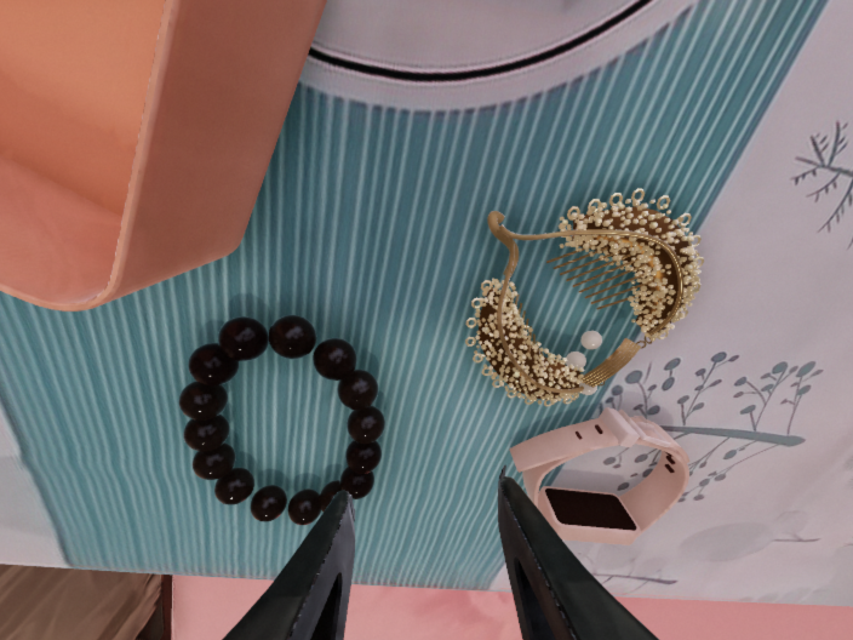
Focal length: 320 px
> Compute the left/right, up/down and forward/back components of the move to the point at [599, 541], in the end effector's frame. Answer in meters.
0.081 meters to the right, 0.065 meters down and 0.022 meters forward
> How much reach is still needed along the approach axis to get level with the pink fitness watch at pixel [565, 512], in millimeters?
about 30 millimeters
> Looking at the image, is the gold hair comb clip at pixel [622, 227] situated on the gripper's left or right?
right
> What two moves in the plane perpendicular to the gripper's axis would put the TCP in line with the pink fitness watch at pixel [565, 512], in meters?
0.066 meters to the right and 0.054 meters down
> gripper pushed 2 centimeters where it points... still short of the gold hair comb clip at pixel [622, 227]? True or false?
true
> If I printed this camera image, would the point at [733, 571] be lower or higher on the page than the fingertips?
lower
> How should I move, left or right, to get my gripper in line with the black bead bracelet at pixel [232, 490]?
left
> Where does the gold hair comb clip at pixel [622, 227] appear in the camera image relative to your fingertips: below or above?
above
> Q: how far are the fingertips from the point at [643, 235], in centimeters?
about 10.1 centimeters
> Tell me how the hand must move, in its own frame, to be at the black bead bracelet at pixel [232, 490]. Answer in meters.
0.082 meters to the left, 0.032 meters down and 0.029 meters forward
